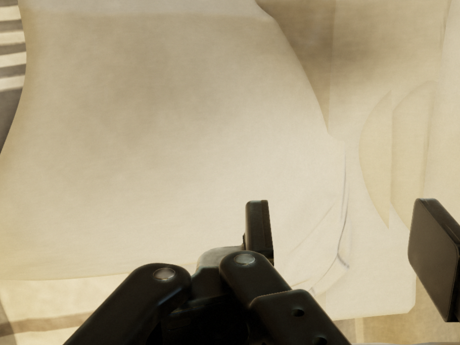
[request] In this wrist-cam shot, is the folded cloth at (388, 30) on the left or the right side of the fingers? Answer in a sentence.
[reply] Measured against the claw, the folded cloth at (388, 30) lies right.
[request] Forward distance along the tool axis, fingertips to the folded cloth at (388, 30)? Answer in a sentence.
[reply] The approach depth from the fingertips to the folded cloth at (388, 30) is about 0.099 m.
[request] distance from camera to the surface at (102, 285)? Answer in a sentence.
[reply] From the viewpoint of this photo, the surface at (102, 285) is 0.315 m away.
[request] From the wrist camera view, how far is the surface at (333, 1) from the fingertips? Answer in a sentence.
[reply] The gap between the jaw tips and the surface at (333, 1) is about 0.112 m.
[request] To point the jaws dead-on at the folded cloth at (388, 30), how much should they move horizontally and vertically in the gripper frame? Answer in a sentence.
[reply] The in-plane displacement from the gripper axis to the folded cloth at (388, 30) amounts to 0.035 m to the right and 0.049 m up.
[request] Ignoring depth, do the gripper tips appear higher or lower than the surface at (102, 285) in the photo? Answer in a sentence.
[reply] The gripper tips are higher in the photo.
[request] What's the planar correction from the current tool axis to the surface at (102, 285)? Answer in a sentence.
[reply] The sideways and vertical offset from the gripper's axis to the surface at (102, 285) is 0.111 m to the left and 0.094 m down.
